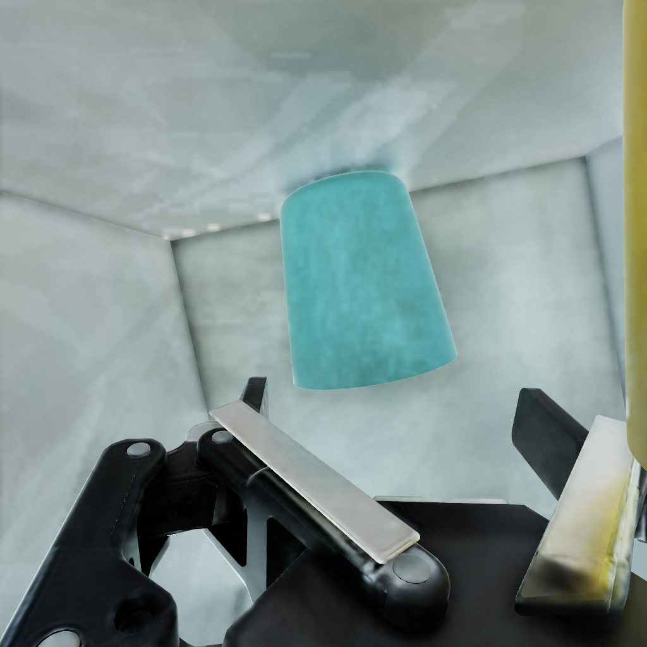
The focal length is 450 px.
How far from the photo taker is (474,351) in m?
0.261

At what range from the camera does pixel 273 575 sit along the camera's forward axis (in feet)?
0.309

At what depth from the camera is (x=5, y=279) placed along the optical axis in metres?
0.126

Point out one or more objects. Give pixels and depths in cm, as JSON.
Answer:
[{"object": "teal cup", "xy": [364, 247], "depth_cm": 17.5}]

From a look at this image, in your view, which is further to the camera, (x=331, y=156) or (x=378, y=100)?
(x=331, y=156)

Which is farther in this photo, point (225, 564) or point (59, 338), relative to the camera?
point (225, 564)

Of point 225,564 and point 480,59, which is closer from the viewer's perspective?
point 480,59

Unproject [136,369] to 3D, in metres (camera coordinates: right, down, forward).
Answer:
(-0.079, 0.020, 0.191)

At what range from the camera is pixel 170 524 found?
0.345ft

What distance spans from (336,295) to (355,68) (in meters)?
0.090

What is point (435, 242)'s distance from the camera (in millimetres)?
257

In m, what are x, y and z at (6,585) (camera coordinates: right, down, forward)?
(-0.075, 0.062, 0.107)

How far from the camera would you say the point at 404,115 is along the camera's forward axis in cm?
13.2

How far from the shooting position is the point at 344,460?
0.268 meters

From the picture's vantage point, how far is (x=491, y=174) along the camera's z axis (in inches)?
9.85

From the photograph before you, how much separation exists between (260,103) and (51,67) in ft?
0.143

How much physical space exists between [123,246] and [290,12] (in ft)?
0.502

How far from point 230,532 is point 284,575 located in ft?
0.122
